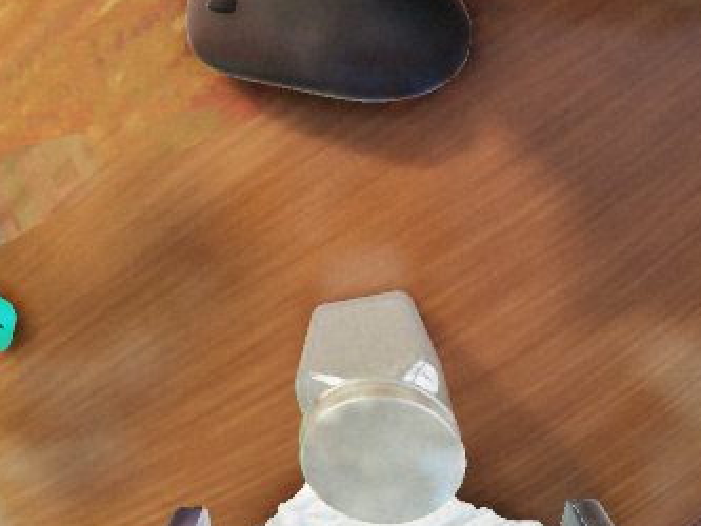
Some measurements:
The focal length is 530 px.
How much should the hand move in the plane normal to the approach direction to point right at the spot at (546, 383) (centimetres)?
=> right 8.5cm; down 3.2cm
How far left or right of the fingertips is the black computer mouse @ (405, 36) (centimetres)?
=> right 1.1cm
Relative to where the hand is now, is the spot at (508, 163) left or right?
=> right
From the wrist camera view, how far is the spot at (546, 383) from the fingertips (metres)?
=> 0.162m
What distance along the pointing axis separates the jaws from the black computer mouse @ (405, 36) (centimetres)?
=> 10.4cm
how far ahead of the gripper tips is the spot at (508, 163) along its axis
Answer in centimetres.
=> 13.3cm
